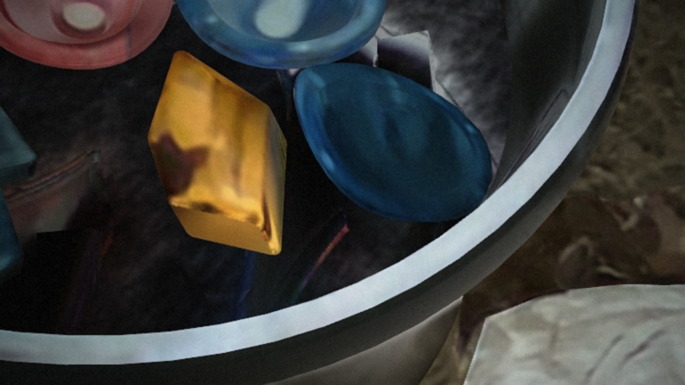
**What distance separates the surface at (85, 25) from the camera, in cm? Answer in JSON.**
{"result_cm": 65.0}

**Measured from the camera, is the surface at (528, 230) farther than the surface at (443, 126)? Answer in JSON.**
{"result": false}

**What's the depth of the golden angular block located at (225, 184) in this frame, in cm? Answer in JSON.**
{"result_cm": 56.8}

